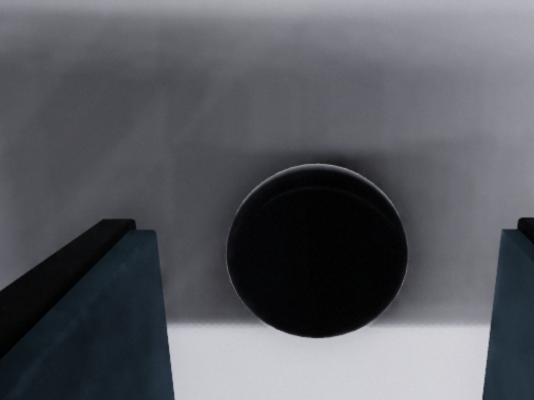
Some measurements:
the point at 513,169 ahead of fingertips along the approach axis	3.0 cm.
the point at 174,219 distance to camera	9.7 cm.
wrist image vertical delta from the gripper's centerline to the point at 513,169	Up by 1.5 cm.
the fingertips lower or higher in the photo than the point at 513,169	Lower.
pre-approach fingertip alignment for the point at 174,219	Left by 2.8 cm / up by 0.5 cm.
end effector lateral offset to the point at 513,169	Right by 3.4 cm.
